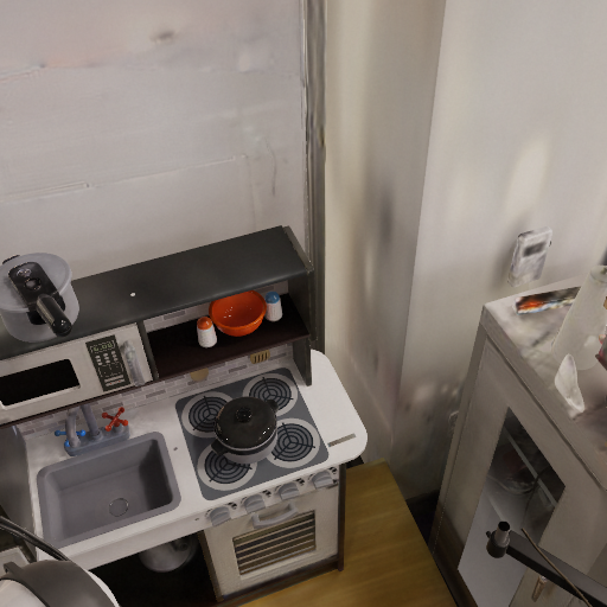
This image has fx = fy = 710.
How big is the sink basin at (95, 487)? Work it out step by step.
Physical size ≈ 25.5 cm
Opposite edges: (40, 511), (173, 467)
Size in the image = √((173 - 40)² + (511 - 467)²) = 140 px
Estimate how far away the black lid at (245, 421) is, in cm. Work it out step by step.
Physical size ≈ 11.7 cm
Opposite edges: (224, 443), (266, 401)
Size in the image = √((266 - 224)² + (443 - 401)²) = 59 px
Depth = focal length × physical size / size in the image = 710 × 11.7 / 59 = 140.8 cm
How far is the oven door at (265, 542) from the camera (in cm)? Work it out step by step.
Physical size ≈ 28.7 cm
Opposite edges: (213, 561), (337, 518)
Size in the image = √((337 - 213)² + (561 - 518)²) = 131 px
Depth = focal length × physical size / size in the image = 710 × 28.7 / 131 = 155.5 cm
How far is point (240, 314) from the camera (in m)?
1.387
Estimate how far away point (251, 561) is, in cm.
160.5
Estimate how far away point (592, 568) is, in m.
1.276
